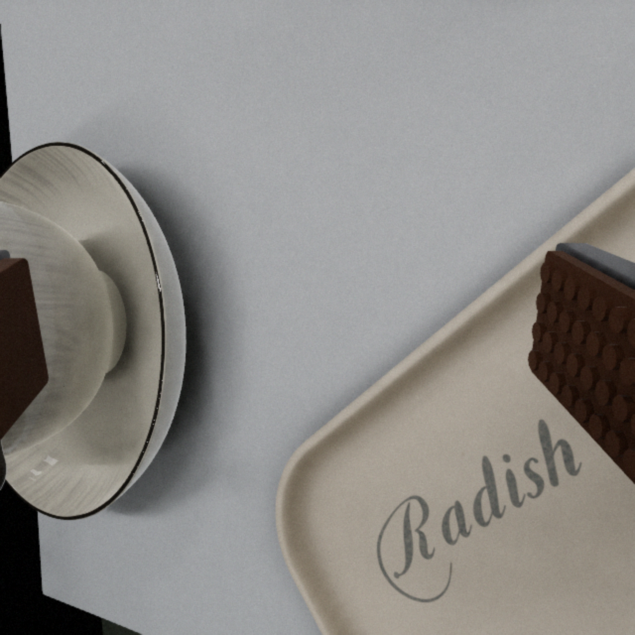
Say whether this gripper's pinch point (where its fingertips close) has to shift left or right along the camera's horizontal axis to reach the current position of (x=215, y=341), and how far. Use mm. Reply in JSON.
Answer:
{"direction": "left", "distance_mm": 41}

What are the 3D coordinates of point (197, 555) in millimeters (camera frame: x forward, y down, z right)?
(276, 112, -56)

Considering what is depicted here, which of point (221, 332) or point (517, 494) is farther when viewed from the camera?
point (221, 332)

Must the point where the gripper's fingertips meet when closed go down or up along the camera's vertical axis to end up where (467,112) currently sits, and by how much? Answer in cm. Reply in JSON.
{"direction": "up", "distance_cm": 6.1}

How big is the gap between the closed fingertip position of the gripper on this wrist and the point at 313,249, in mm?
127

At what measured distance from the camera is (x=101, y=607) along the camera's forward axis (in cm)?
32.4

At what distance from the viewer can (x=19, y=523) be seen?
1369 millimetres

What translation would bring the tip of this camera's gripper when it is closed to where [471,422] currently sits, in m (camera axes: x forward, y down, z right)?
(0.086, 0.038, 0.055)

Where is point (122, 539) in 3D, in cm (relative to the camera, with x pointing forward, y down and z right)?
(31.1, 11.8, -10.4)

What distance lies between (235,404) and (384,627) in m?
0.106

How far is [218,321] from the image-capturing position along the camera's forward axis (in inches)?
10.27

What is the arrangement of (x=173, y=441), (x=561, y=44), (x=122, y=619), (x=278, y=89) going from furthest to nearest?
1. (x=122, y=619)
2. (x=173, y=441)
3. (x=278, y=89)
4. (x=561, y=44)

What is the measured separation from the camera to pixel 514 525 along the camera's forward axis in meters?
0.181

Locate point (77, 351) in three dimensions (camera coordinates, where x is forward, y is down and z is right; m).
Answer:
(0.233, 0.014, -0.096)

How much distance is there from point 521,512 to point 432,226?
95 mm

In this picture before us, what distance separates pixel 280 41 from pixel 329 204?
71 mm

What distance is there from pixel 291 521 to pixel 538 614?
92mm

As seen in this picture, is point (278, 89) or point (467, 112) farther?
point (278, 89)

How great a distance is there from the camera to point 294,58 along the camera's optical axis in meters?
0.229

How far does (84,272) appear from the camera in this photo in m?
0.245

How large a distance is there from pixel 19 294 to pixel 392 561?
6.67 inches

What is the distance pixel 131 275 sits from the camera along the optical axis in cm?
28.3

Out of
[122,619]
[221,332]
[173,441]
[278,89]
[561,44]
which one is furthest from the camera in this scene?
[122,619]

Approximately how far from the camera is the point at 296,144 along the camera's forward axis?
0.756 feet

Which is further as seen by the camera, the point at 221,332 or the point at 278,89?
the point at 221,332

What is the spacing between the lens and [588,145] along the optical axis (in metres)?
0.167

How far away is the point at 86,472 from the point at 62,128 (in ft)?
0.625
